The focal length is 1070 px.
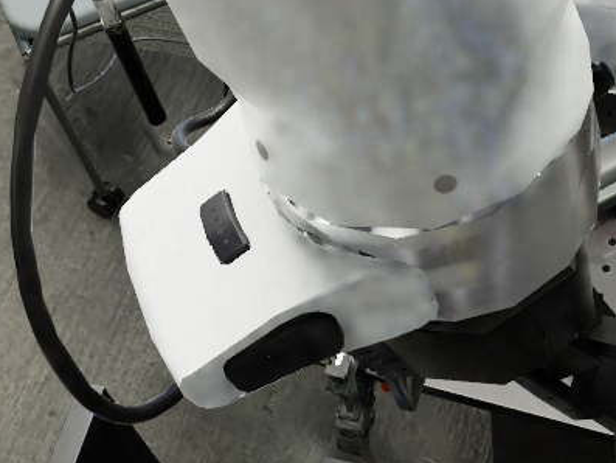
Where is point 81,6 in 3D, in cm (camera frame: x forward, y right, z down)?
(151.6, -31.4, -31.2)

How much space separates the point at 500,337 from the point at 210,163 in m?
0.097

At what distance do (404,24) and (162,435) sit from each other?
1.537 meters

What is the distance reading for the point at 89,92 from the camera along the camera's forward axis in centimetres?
206.7

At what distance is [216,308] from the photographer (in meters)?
0.270

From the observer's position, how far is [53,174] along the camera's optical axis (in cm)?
197.1

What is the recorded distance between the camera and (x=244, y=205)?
0.912 feet

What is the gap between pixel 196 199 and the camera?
0.942ft

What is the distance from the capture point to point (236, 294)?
0.882ft

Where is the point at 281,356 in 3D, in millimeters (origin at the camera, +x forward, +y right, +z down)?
(274, -6, 31)

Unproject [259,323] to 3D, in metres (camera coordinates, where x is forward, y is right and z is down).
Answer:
(0.262, -0.011, 0.022)

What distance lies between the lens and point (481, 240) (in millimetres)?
246

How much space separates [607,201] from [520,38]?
2.147ft

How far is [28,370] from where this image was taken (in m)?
1.761

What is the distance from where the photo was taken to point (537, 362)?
0.323 meters

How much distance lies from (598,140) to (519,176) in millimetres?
48
